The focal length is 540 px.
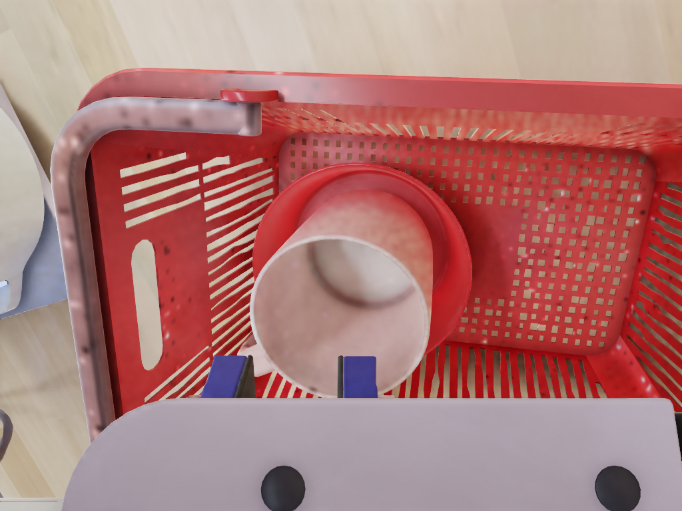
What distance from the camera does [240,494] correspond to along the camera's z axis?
7.2 cm

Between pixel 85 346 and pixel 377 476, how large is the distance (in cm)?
16.9

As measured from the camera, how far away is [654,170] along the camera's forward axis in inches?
11.35

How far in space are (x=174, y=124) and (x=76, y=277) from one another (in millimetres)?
71

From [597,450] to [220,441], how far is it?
5.2cm

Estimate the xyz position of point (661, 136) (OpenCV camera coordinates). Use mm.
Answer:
(127, -47, 214)

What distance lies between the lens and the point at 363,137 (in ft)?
1.020

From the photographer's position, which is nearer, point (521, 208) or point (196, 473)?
point (196, 473)

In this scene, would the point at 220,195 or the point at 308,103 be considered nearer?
the point at 308,103

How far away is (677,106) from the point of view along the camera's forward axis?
0.151 meters

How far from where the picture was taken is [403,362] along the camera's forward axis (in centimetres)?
24.7

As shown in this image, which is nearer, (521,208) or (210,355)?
(210,355)

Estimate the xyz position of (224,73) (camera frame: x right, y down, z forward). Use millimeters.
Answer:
(-37, -58, 172)

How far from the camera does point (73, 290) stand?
0.199 m

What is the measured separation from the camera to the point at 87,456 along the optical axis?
0.241 feet

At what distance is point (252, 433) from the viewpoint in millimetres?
74

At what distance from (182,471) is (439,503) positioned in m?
0.035
